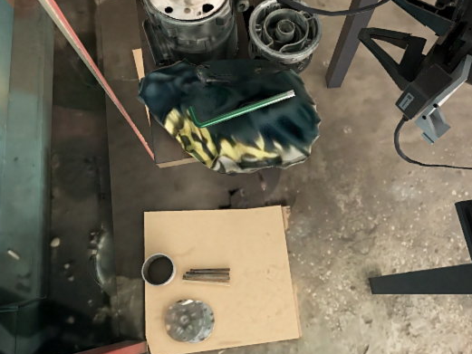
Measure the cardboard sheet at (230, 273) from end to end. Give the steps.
Physical span ~ 36.8 cm
Edge pixels: (145, 285), (288, 265)
Span in the image = sqrt((288 - 145)**2 + (285 - 265)**2) = 144 px
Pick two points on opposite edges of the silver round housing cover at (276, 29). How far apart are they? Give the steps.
Physical span ~ 10.8 cm
Edge pixels: (249, 18), (316, 47)
Span in the image = sqrt((316 - 249)**2 + (47 - 18)**2) = 73 px
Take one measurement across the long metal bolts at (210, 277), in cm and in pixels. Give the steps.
Physical span ~ 11.8 cm
Edge pixels: (183, 277), (229, 277)
Span in the image = 229 - 183 = 46 px
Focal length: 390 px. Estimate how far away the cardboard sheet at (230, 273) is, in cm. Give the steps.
Distance from the camera = focal length * physical span / span in the image = 390 * 36.8 / 144 = 99.7 cm
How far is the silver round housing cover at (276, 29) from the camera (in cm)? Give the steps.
Distance from the camera = focal length * physical span / span in the image = 390 * 10.8 / 73 = 57.7 cm
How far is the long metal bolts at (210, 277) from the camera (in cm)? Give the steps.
Distance from the camera = focal length * physical span / span in the image = 390 * 11.8 / 46 = 100.0 cm
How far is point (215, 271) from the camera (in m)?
1.011
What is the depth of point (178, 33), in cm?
49.6
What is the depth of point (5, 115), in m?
1.031
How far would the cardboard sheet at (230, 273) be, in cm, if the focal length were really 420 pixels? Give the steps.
Distance from the camera = focal length * physical span / span in the image = 420 * 36.8 / 144 = 107.3 cm
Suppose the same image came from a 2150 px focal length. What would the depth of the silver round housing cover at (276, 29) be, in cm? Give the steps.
Distance from the camera = focal length * physical span / span in the image = 2150 * 10.8 / 73 = 318.1 cm
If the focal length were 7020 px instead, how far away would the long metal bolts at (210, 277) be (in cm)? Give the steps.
Distance from the camera = focal length * physical span / span in the image = 7020 * 11.8 / 46 = 1800.8 cm
